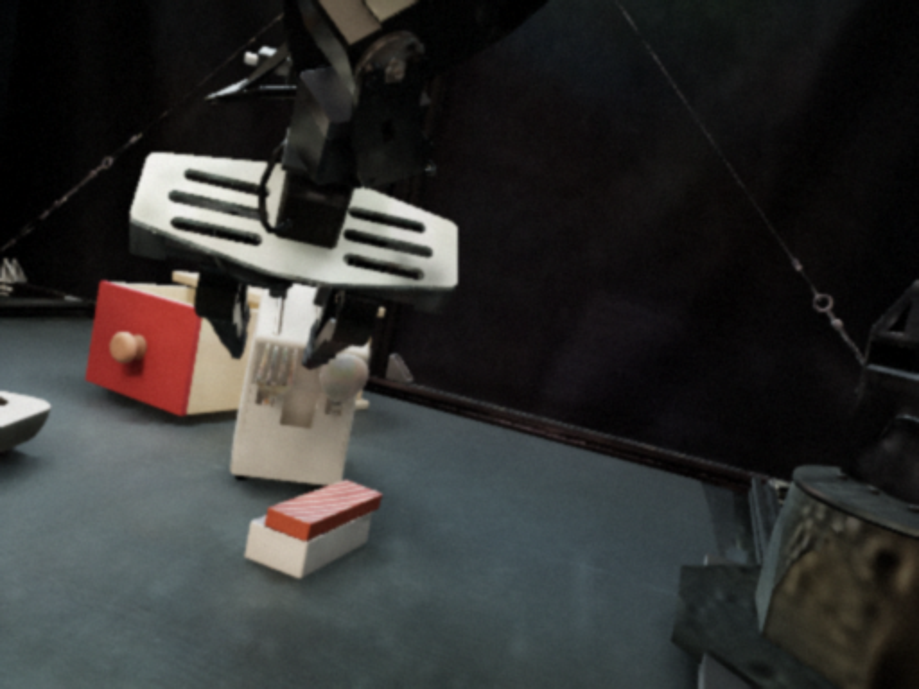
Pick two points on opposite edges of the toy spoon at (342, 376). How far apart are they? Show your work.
Real span ≈ 3.2 cm
Edge pixels: (326, 395), (358, 358)
Span in pixels = sqrt((358 - 326)^2 + (395 - 358)^2) = 49 px
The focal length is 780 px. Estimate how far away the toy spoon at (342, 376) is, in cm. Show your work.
Distance from the camera = focal length * real span / span in pixels = 780 * 3.2 / 49 = 50.9 cm
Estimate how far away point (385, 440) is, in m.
0.703
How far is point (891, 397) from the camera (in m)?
0.376
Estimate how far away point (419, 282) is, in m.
0.369
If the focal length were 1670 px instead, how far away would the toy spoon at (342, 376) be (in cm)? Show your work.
Distance from the camera = focal length * real span / span in pixels = 1670 * 3.2 / 49 = 109.1 cm
